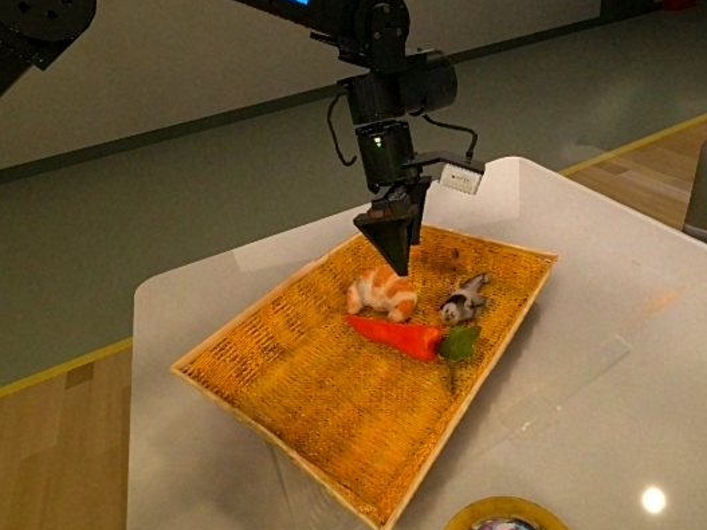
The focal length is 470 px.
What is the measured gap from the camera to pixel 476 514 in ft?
1.23

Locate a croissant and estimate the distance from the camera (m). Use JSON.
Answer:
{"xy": [395, 297], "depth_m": 0.634}

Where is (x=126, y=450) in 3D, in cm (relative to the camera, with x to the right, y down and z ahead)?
(-66.9, 55.1, 155.2)

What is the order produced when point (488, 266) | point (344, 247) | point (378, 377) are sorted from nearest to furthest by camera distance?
point (378, 377), point (488, 266), point (344, 247)

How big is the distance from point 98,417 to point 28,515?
0.31 meters

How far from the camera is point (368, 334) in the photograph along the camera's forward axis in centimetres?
60.1

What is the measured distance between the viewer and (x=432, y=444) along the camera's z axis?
43.0cm

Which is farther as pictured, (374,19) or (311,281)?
(311,281)

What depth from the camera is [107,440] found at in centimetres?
159.9

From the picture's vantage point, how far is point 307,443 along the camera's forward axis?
516mm

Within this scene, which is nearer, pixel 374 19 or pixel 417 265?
pixel 374 19

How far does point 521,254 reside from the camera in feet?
2.02

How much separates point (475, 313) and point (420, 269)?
0.14 m

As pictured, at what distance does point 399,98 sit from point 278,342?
0.34 m

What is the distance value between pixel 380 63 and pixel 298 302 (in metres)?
0.34

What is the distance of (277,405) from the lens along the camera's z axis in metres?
0.57

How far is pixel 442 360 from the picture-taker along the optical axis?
0.57 m

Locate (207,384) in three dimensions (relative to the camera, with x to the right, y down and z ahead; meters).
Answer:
(-0.162, 0.134, 0.570)
